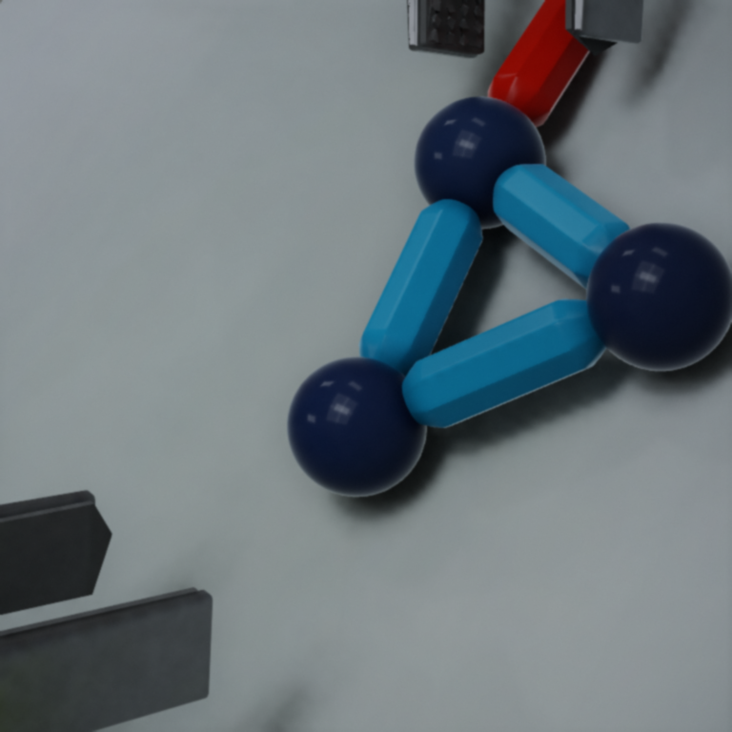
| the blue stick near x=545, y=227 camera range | 53.3 centimeters |
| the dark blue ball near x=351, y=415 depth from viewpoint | 52.3 centimeters |
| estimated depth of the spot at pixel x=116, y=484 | 60.6 centimeters |
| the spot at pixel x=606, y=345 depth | 50.7 centimeters |
